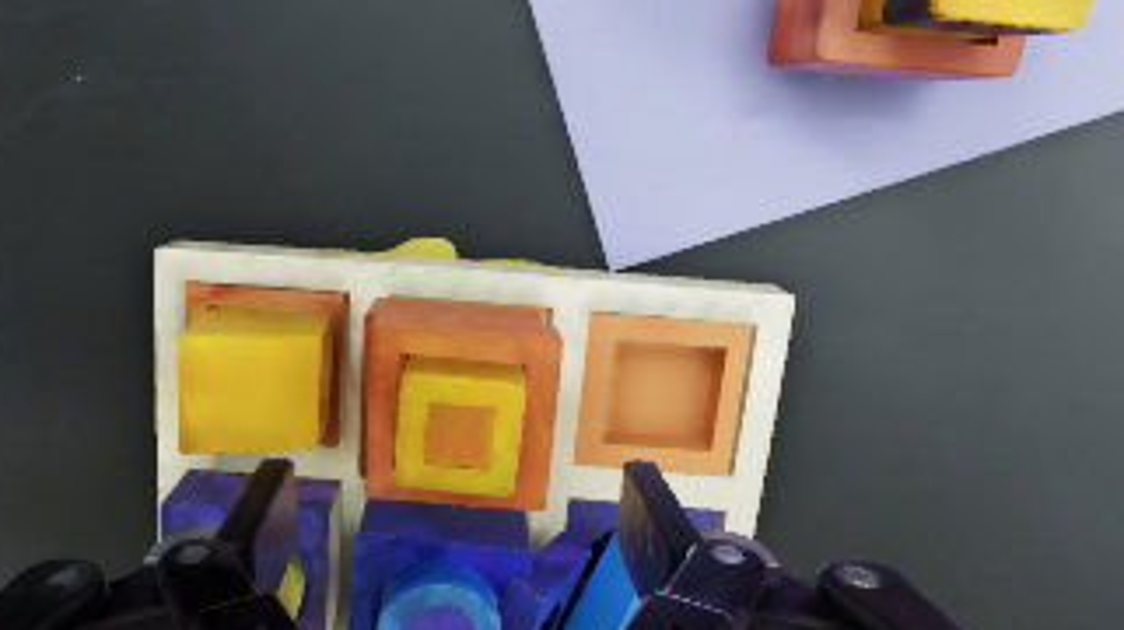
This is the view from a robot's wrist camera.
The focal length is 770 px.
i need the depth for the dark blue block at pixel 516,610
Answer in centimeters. 23.3 centimeters.
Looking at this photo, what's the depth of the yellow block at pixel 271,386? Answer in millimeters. 239 millimeters.
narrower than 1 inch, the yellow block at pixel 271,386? Nope.
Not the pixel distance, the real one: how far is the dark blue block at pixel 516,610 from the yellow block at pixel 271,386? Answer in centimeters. 10.1 centimeters.
